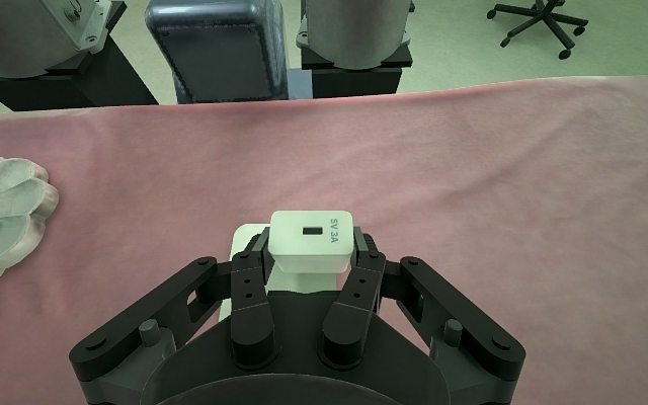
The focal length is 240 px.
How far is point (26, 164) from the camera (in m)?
0.27
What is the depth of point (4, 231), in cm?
24.0
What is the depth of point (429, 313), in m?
0.10
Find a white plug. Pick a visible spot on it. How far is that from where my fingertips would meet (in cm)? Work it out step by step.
Where the fingertips would meet: at (312, 241), depth ≈ 16.7 cm
White plug: at (308, 240), depth ≈ 14.3 cm
Forward = object depth - fingertip depth = 14.3 - 16.7 = -2.4 cm
Right of the fingertips ≈ -0.2 cm
Down from the fingertips ≈ -0.4 cm
Straight-line distance = √(forward² + right² + down²) = √((-2.4)² + (-0.2)² + (-0.4)²) = 2.4 cm
